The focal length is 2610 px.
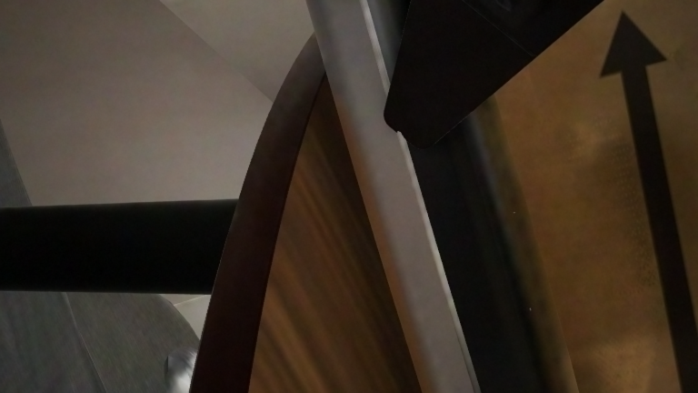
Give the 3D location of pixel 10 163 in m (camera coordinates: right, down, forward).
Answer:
(-0.206, -0.020, 1.584)

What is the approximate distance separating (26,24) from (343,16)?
1.92m

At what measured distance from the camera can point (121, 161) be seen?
2.34 metres

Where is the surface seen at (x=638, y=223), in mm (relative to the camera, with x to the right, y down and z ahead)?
(72, 7, 646)

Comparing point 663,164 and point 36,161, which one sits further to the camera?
point 36,161

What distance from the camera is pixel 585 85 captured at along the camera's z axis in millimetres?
667

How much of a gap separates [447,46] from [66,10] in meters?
1.93

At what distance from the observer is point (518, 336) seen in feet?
1.71

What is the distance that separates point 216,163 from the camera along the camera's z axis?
2309 mm

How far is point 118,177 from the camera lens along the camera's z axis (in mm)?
2336

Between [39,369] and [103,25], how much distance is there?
921 millimetres

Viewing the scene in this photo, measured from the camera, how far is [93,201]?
2.34m

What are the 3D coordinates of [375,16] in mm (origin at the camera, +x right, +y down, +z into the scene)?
(5, -35, 509)

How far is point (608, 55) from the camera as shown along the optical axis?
2.193 ft

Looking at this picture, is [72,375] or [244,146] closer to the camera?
[72,375]

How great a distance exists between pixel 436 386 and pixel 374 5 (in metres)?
0.08

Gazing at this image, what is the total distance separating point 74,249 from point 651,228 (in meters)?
0.25

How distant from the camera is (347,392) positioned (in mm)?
506

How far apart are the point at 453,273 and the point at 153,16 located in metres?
1.87

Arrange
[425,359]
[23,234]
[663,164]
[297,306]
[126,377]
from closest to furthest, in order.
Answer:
[297,306], [425,359], [663,164], [23,234], [126,377]

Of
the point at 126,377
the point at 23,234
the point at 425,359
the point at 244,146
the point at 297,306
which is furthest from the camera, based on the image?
the point at 244,146

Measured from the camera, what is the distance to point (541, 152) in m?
0.66

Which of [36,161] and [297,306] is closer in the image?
[297,306]
